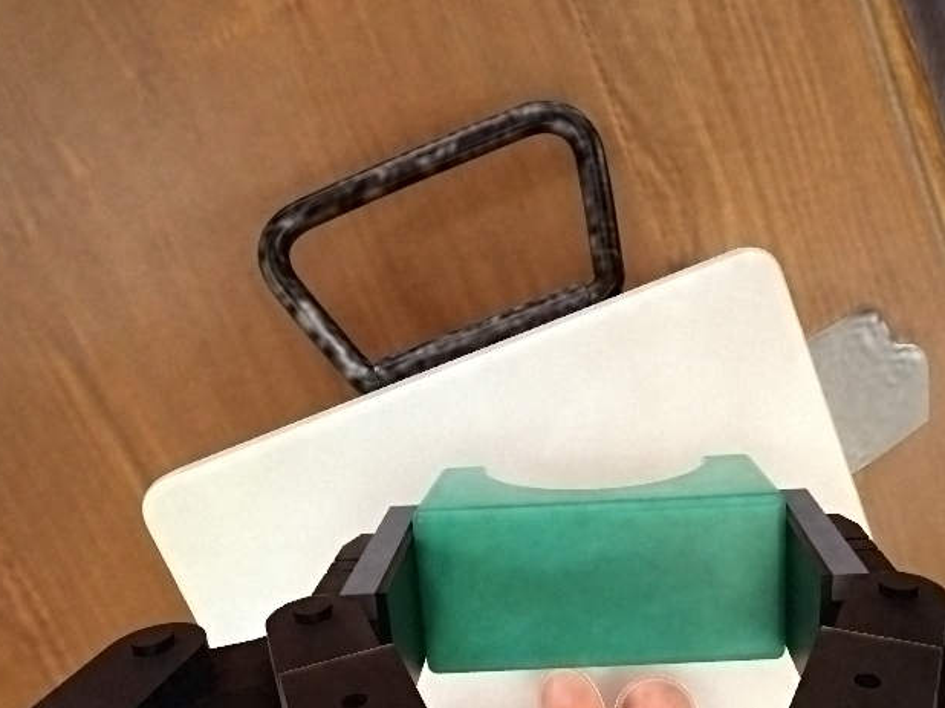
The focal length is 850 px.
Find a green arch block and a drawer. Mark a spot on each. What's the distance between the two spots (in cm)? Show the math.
Green arch block: at (591, 568), depth: about 13.7 cm
Drawer: at (529, 124), depth: about 22.9 cm
Difference across the image: about 10.6 cm
Depth difference = 22.9 - 13.7 = 9.2 cm
Straight-line distance = sqrt(difference across the image^2 + depth difference^2) = sqrt(10.6^2 + 9.2^2) = 14.0 cm
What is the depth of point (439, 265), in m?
0.275
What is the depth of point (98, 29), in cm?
26.1
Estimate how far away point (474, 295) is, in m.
0.277
